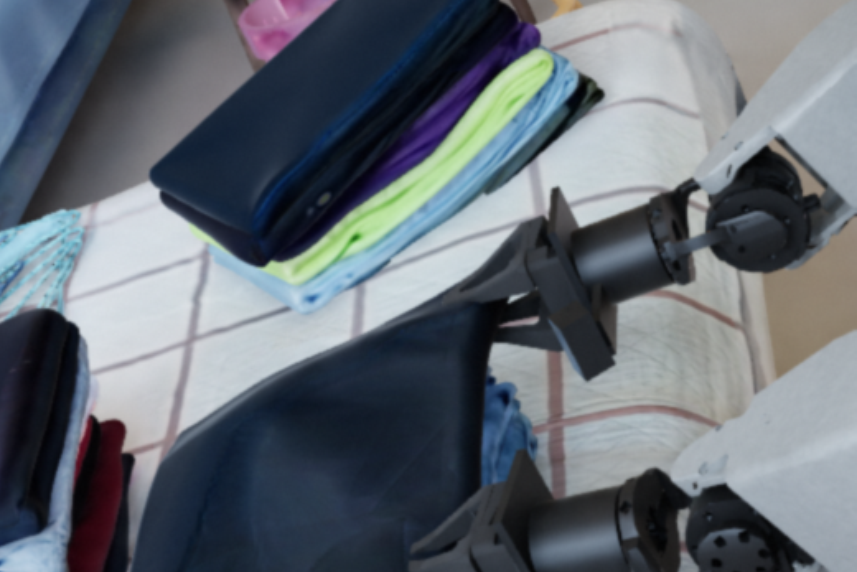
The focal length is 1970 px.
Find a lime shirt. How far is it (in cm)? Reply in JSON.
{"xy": [368, 221], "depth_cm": 176.0}
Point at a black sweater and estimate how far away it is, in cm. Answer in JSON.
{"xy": [325, 556], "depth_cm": 120.4}
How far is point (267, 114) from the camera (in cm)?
182.0
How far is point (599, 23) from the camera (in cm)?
199.8
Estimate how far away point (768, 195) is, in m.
1.25
